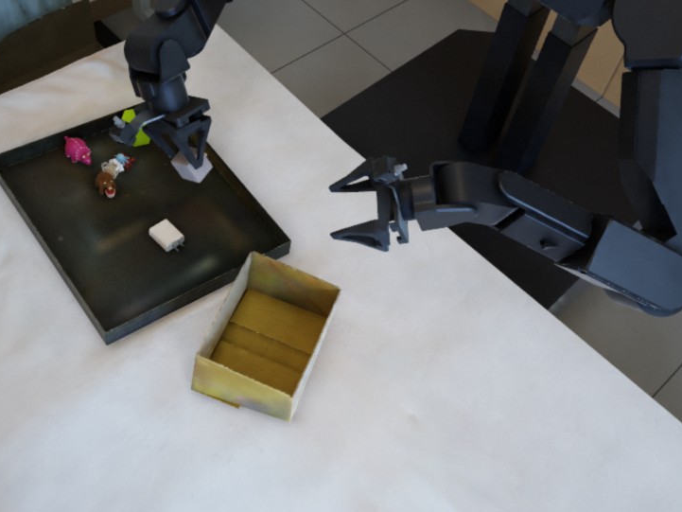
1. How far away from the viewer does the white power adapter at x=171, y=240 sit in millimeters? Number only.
1244
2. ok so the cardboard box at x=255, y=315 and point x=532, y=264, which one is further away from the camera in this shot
point x=532, y=264
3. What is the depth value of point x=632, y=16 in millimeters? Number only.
1061
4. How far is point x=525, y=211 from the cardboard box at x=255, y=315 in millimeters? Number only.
421
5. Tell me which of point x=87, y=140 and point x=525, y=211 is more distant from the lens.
point x=87, y=140
